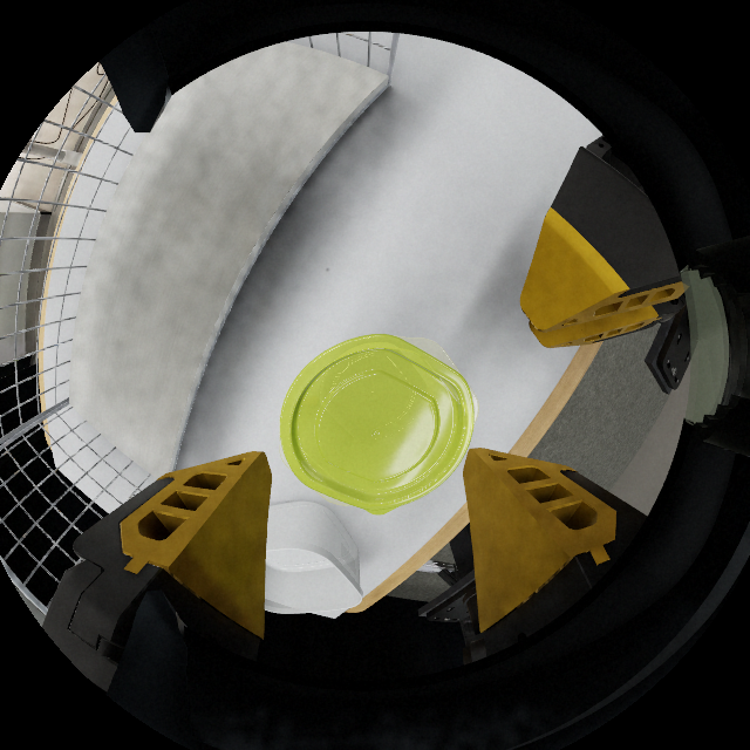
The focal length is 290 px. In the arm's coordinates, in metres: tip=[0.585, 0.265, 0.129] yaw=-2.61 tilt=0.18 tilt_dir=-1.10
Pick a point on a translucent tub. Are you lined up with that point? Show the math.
Translucent tub: at (443, 358)
Where the gripper would land: (365, 400)
Error right in the image ≈ 0.038 m
Error up in the image ≈ 0.023 m
Image right, in the arm's axes = (cos(yaw), sin(yaw)) = (cos(-2.61), sin(-2.61)) = (-0.862, -0.507)
Image up, in the arm's axes = (-sin(yaw), cos(yaw)) = (0.507, -0.862)
Move = error right × image right + error up × image up = 0.038 × (-0.862, -0.507) + 0.023 × (0.507, -0.862) = (-0.021, -0.039) m
Target = tip + move = (0.585, 0.265) + (-0.021, -0.039) = (0.564, 0.226) m
Length of the move = √((-0.021)² + (-0.039)²) = 0.044 m
Lined up (within 0.02 m)? 0.044 ≥ 0.02, so no
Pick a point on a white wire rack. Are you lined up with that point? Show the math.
White wire rack: at (224, 121)
Where the gripper would land: (365, 400)
Error right in the image ≈ -0.096 m
Error up in the image ≈ 0.184 m
Image right, in the arm's axes = (cos(yaw), sin(yaw)) = (cos(-2.61), sin(-2.61)) = (-0.862, -0.507)
Image up, in the arm's axes = (-sin(yaw), cos(yaw)) = (0.507, -0.862)
Move = error right × image right + error up × image up = -0.096 × (-0.862, -0.507) + 0.184 × (0.507, -0.862) = (0.176, -0.110) m
Target = tip + move = (0.585, 0.265) + (0.176, -0.110) = (0.761, 0.155) m
Length of the move = √(0.176² + (-0.110)²) = 0.208 m
Lined up (within 0.02 m)? 0.208 ≥ 0.02, so no
